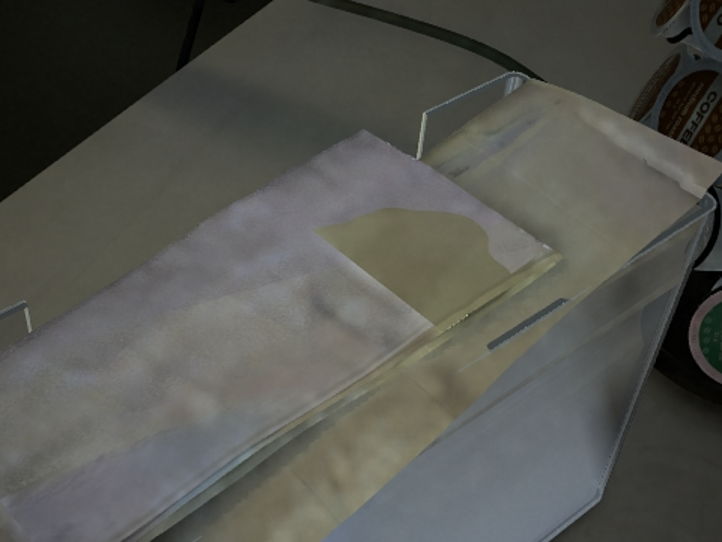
From the camera's viewpoint, the closer of the green cable at 501,59 and the spot at pixel 703,309 is the spot at pixel 703,309.
From the camera's viewpoint, the closer of the spot at pixel 194,401 and the spot at pixel 29,226 is the spot at pixel 194,401.
From the camera's viewpoint, the closer of the spot at pixel 435,17 and the spot at pixel 691,440 is the spot at pixel 691,440.
The photo places the spot at pixel 602,500 at a depth of 50.7 cm.
Measured from the camera, the spot at pixel 608,509 is 50.4 cm away.
The actual distance between the spot at pixel 691,440 and the green cable at 501,59 is close to 27.1 cm.
